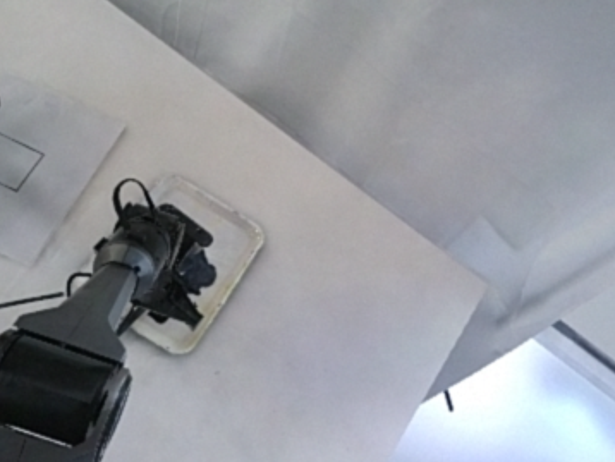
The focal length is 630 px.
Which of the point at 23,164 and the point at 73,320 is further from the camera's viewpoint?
the point at 23,164

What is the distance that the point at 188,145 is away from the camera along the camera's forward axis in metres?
1.067

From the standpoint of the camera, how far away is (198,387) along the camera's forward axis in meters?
0.862

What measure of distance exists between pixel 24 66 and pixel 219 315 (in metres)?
0.540

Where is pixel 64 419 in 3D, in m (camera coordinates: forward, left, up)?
(0.400, 0.160, -0.124)

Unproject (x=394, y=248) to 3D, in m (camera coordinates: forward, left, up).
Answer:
(1.091, -0.148, -0.031)

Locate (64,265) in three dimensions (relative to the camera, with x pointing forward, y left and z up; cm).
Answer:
(89.1, 35.1, -5.0)

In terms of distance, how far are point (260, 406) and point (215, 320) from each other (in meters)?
0.142

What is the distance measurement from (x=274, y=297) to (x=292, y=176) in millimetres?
241

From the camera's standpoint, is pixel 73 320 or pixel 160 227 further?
pixel 160 227

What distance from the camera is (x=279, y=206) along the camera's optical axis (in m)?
1.060

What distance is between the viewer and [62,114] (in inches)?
40.06

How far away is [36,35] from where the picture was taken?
3.563 feet

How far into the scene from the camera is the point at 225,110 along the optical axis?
1.131 metres

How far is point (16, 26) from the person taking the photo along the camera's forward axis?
3.549 ft

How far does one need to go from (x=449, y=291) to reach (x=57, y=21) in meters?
0.833

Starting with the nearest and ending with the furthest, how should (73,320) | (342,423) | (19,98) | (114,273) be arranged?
(73,320), (114,273), (342,423), (19,98)

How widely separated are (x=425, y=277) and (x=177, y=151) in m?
0.468

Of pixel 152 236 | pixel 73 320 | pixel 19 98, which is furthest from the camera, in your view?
pixel 19 98

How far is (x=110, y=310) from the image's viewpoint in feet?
1.559

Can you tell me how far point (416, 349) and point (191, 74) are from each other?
0.625 meters

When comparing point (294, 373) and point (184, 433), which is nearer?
point (184, 433)

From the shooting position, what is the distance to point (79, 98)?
1.047m
